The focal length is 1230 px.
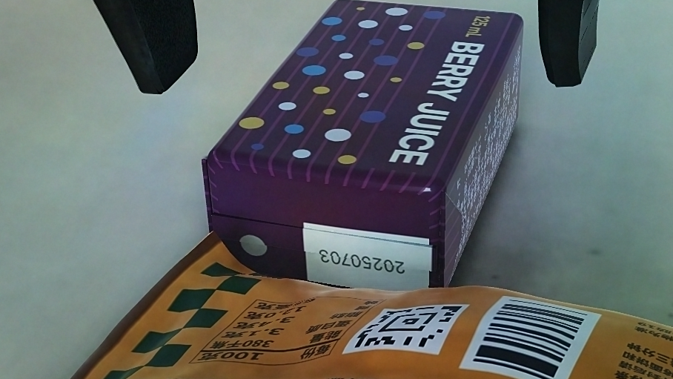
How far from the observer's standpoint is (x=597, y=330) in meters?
0.185

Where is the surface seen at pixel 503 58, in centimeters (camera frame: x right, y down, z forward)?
(3.9, -3.0, 28.6)

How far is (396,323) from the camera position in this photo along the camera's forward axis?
185mm

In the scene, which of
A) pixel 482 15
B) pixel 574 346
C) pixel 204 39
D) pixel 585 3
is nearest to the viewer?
pixel 574 346

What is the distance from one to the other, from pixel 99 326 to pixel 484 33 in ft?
0.379

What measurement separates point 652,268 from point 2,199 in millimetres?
154

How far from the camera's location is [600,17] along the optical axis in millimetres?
382

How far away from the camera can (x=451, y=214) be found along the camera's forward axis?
0.246 meters

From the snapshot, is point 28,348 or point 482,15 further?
point 482,15

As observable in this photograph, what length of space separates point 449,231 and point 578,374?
2.99 inches

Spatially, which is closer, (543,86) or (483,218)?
(483,218)

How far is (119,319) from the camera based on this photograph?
254 mm

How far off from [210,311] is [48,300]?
0.062 metres

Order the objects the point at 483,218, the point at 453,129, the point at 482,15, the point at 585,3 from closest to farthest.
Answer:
1. the point at 585,3
2. the point at 453,129
3. the point at 483,218
4. the point at 482,15

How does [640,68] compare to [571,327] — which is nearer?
[571,327]

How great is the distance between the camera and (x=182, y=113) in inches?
13.19

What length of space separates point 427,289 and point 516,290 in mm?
56

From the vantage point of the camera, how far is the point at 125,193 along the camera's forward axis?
0.299 m

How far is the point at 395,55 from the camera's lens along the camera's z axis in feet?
0.945

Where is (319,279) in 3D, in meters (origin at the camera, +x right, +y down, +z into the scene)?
(-0.004, 0.019, 0.258)

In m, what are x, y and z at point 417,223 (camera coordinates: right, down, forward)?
(0.016, 0.007, 0.243)

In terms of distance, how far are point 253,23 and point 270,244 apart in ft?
0.481

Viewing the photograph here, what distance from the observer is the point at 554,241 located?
27.4 cm
